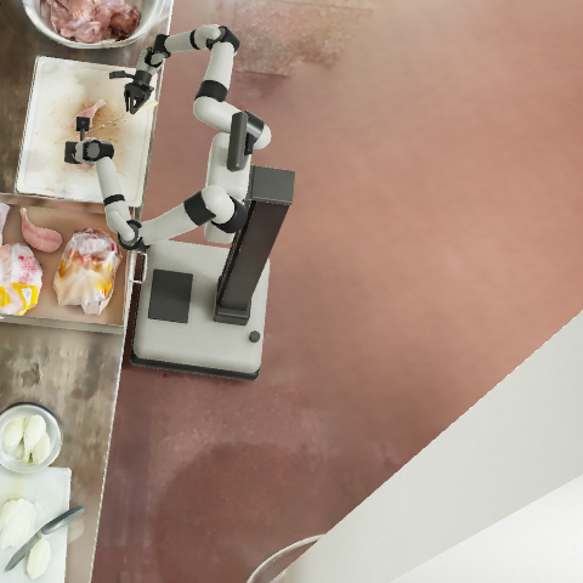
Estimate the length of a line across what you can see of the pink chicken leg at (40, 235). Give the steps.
Real size ≈ 13.8 cm
Edges: (23, 222), (56, 248)
Size in the image = √((56 − 23)² + (248 − 222)²) = 42 px
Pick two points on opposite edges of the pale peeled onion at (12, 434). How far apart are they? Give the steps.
Real size ≈ 11.7 cm
Edges: (6, 454), (18, 416)
Size in the image = √((18 − 6)² + (454 − 416)²) = 40 px
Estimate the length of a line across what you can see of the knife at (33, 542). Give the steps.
Real size ≈ 27.0 cm
Edges: (7, 563), (81, 505)
Size in the image = √((81 − 7)² + (563 − 505)²) = 94 px
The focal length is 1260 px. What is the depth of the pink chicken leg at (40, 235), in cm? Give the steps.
Distance = focal length × real size ÷ size in the image = 1260 × 13.8 ÷ 42 = 414.0 cm
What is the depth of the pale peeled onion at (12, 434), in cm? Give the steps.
Distance = focal length × real size ÷ size in the image = 1260 × 11.7 ÷ 40 = 368.6 cm
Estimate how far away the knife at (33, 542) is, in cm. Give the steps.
Distance = focal length × real size ÷ size in the image = 1260 × 27.0 ÷ 94 = 361.9 cm
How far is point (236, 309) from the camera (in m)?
4.579
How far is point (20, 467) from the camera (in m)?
3.701
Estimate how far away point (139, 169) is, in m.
4.102
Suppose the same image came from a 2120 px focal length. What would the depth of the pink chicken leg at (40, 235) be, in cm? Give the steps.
Distance = focal length × real size ÷ size in the image = 2120 × 13.8 ÷ 42 = 696.6 cm
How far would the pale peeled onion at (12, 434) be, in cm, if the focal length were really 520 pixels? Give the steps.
Distance = focal length × real size ÷ size in the image = 520 × 11.7 ÷ 40 = 152.1 cm
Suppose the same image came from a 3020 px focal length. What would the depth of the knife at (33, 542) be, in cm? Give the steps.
Distance = focal length × real size ÷ size in the image = 3020 × 27.0 ÷ 94 = 867.4 cm
